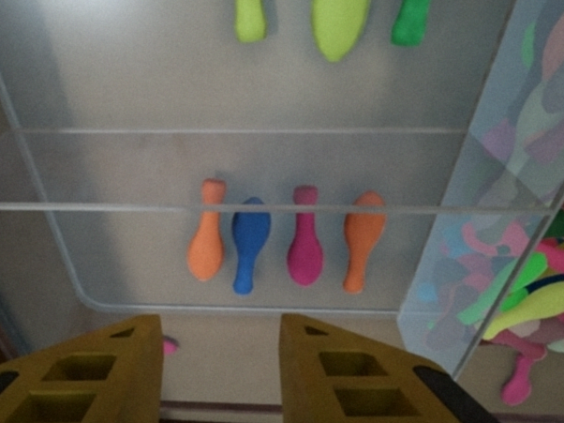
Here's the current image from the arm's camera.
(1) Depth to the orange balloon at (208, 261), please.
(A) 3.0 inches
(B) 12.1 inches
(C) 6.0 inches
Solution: (C)
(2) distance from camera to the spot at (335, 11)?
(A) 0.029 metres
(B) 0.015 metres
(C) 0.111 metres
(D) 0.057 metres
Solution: (C)
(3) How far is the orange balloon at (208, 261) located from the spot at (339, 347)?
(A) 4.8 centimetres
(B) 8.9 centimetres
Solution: (B)
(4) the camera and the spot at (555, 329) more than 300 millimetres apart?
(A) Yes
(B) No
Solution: (B)
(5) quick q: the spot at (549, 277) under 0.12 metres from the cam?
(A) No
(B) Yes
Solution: (A)
